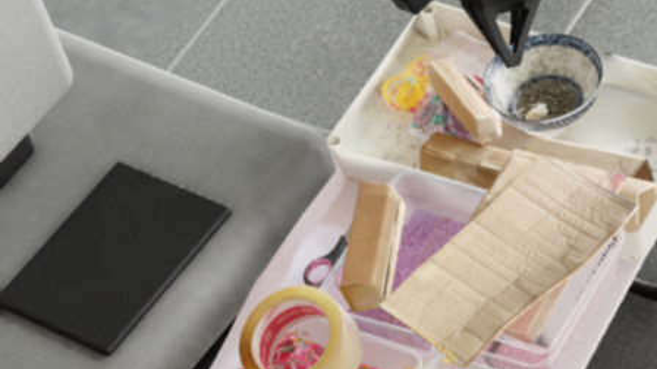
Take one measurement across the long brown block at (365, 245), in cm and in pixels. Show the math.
Physical size ≈ 4.8 cm
Endpoints: (347, 243), (397, 251)
Size in the image = √((397 - 347)² + (251 - 243)²) = 51 px
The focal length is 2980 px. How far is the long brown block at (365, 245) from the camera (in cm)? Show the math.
Distance = focal length × physical size / size in the image = 2980 × 4.8 / 51 = 280.5 cm
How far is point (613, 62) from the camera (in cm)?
291.0
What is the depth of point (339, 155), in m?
2.91
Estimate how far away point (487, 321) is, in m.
2.62
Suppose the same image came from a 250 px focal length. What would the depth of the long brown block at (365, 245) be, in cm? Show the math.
Distance = focal length × physical size / size in the image = 250 × 4.8 / 51 = 23.5 cm
